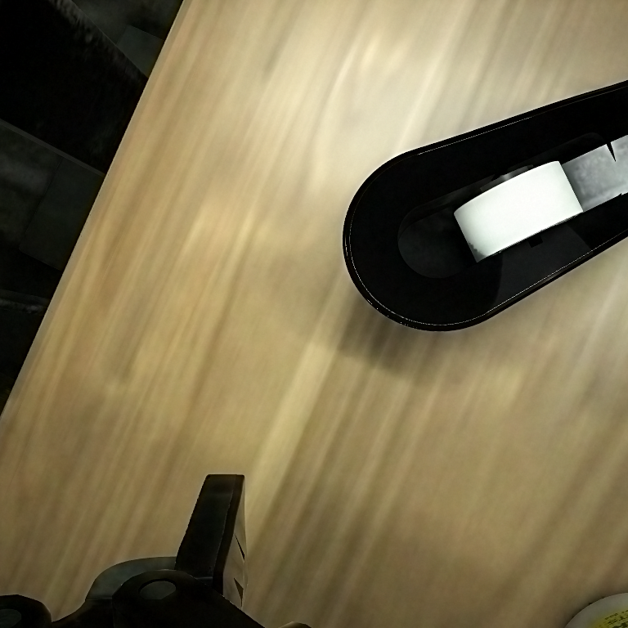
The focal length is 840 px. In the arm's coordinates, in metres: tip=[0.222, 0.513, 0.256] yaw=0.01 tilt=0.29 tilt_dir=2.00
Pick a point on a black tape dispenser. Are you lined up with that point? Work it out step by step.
Black tape dispenser: pixel (483, 201)
Where the gripper would land: (423, 418)
Gap right in the picture ≈ 0.018 m
Gap up in the picture ≈ 0.077 m
Picture right, in the arm's axes = (cos(yaw), sin(yaw)) = (cos(0.01), sin(0.01)) = (1.000, 0.010)
Picture up, in the arm's axes = (-sin(yaw), cos(yaw)) = (-0.010, 1.000)
Move = gap right × picture right + gap up × picture up = 0.018 × (1.000, 0.010) + 0.077 × (-0.010, 1.000) = (0.017, 0.077) m
Goal = tip + move = (0.222, 0.513) + (0.017, 0.077) = (0.239, 0.590) m
Distance to move = √(0.017² + 0.077²) = 0.079 m
Lined up (within 0.02 m)? 0.079 ≥ 0.02, so no
